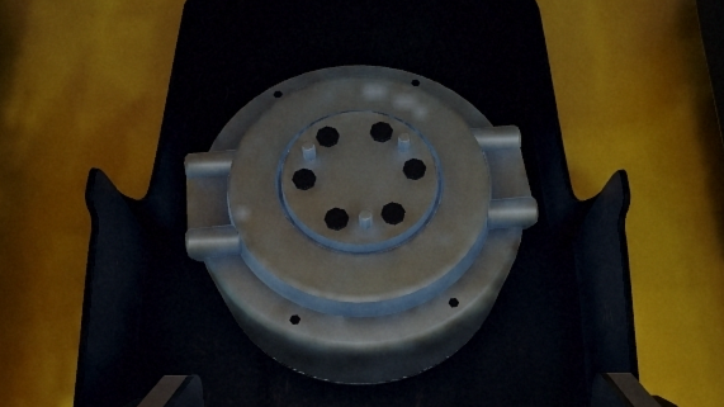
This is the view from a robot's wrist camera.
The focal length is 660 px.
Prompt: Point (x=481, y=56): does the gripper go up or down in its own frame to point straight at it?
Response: up

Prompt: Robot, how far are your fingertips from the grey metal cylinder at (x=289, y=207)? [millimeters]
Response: 60 millimetres

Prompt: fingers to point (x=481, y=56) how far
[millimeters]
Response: 158 millimetres

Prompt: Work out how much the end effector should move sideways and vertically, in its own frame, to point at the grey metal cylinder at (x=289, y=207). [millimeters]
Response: 28 millimetres to the left and 40 millimetres up

